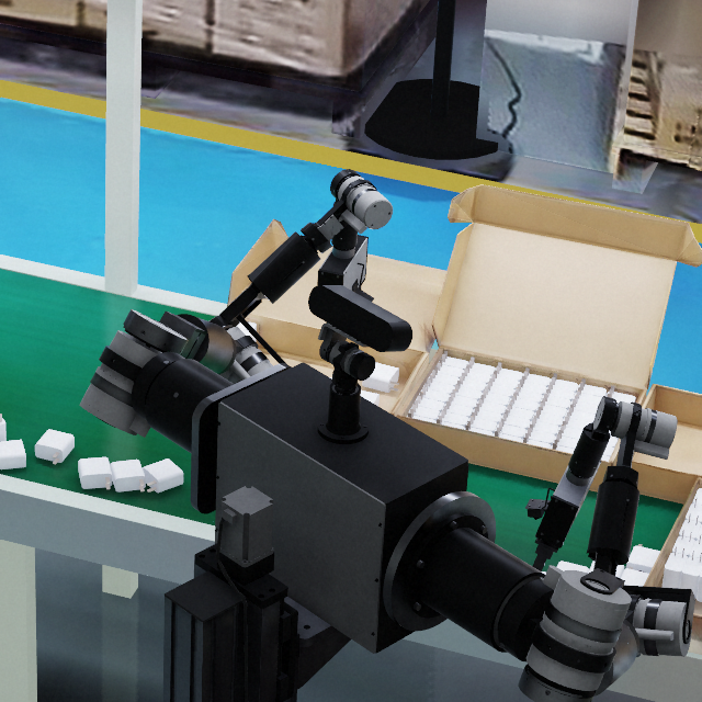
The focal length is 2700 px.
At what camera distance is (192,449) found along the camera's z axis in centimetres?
383.0

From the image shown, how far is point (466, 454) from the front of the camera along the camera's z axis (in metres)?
4.578

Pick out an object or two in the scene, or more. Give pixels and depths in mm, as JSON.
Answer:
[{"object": "open cardboard box", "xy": [595, 328], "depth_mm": 4752}, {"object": "white charger", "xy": [100, 468], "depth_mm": 4467}]

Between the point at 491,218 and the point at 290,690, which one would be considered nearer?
the point at 290,690

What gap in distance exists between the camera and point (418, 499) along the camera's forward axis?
3.623 metres

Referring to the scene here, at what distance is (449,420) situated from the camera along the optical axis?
4602mm

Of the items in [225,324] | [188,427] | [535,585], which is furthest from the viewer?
[225,324]

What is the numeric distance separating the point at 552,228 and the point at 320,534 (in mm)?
1286

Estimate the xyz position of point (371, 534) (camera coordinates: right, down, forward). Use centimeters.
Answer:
(2.7, 24.6, 361.5)

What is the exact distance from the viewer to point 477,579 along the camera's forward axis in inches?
139.97

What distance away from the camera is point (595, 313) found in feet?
15.627

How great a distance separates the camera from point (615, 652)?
3.515 metres

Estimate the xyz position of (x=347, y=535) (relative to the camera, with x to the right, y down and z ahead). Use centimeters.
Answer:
(-0.5, 25.0, 365.5)

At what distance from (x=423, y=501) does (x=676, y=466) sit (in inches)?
42.02

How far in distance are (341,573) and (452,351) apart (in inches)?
44.83

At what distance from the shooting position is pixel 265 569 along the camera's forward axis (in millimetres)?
3677

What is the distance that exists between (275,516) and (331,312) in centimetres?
31.4

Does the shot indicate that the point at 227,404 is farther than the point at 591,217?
No
